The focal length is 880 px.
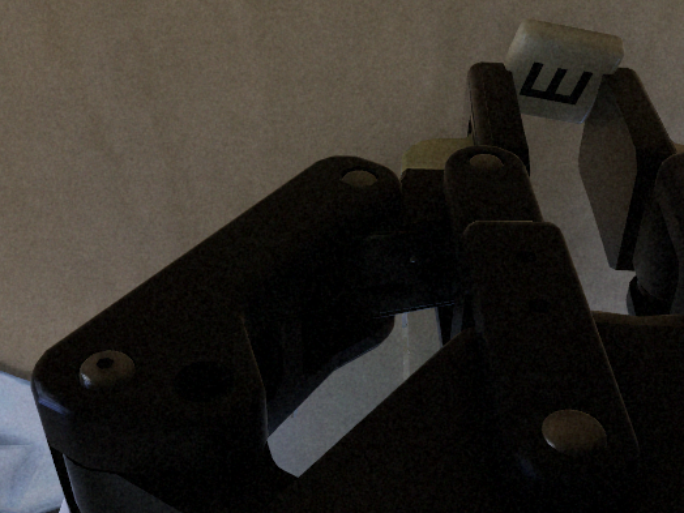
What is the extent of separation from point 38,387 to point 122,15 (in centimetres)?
17.4

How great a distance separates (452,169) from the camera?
12.4 centimetres

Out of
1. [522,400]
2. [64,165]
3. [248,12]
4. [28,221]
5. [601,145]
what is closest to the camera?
[522,400]

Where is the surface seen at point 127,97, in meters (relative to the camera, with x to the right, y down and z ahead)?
(-0.064, -0.047, 0.266)

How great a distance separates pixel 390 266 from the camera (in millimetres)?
124

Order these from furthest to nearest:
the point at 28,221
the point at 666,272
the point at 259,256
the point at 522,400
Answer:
the point at 28,221
the point at 666,272
the point at 259,256
the point at 522,400

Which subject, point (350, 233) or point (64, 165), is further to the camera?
point (64, 165)

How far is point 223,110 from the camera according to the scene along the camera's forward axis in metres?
0.27

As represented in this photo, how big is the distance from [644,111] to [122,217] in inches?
8.32

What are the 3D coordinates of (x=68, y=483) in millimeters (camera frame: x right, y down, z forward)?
(-31, 26, 99)

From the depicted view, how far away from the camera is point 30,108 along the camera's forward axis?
0.27 m

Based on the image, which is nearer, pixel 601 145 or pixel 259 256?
pixel 259 256

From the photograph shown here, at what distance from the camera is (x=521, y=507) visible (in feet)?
0.26

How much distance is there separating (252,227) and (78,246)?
0.764 ft

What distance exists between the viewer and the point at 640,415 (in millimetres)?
88

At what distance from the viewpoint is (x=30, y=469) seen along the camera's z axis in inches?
19.64

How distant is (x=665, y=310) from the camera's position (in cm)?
13.4

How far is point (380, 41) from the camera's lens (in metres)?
0.24

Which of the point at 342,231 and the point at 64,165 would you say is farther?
the point at 64,165

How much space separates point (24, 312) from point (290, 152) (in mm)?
154

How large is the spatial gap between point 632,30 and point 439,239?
143 mm

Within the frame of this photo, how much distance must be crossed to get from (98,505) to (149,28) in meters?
0.18

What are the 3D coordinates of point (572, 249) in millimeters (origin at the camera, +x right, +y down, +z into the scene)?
(84, -2, 318)
